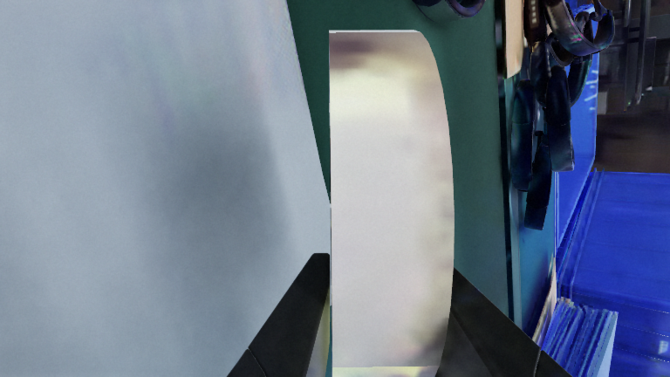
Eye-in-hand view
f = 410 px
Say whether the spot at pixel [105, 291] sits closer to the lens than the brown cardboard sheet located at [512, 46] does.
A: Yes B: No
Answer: A: Yes
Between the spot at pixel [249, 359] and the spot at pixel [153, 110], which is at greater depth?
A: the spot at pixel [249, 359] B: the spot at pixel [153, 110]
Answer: B: the spot at pixel [153, 110]
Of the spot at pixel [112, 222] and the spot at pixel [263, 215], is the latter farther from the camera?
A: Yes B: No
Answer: A: Yes
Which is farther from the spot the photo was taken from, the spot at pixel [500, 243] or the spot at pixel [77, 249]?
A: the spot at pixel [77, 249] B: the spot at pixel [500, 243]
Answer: B: the spot at pixel [500, 243]
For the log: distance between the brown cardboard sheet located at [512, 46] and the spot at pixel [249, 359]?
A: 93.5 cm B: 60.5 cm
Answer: B: 60.5 cm
